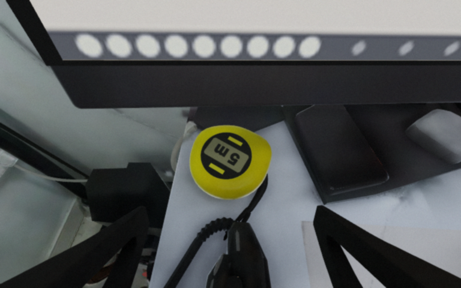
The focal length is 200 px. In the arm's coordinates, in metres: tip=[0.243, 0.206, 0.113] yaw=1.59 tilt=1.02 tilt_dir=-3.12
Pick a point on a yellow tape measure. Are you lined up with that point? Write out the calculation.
Yellow tape measure: at (214, 171)
Going straight down, the gripper lands at: (231, 227)
Error right in the picture ≈ -0.011 m
Error up in the picture ≈ 0.036 m
Picture right, in the arm's axes = (cos(yaw), sin(yaw)) = (cos(1.59), sin(1.59)) = (-0.019, 1.000)
Picture up, in the arm's axes = (-sin(yaw), cos(yaw)) = (-1.000, -0.019)
Move = error right * picture right + error up * picture up = -0.011 * (-0.019, 1.000) + 0.036 * (-1.000, -0.019) = (-0.036, -0.012) m
New position = tip + move = (0.243, 0.206) + (-0.036, -0.012) = (0.207, 0.194) m
Distance to move = sqrt((-0.036)^2 + (-0.012)^2) = 0.038 m
Lined up (within 0.02 m)? 0.038 >= 0.02, so no
